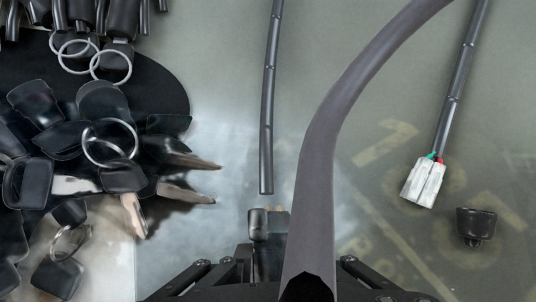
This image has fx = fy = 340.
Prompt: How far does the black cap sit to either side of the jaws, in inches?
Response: 4.0 inches to the right, more or less.

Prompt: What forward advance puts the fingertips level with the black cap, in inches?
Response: 0.5 inches in the pointing direction.

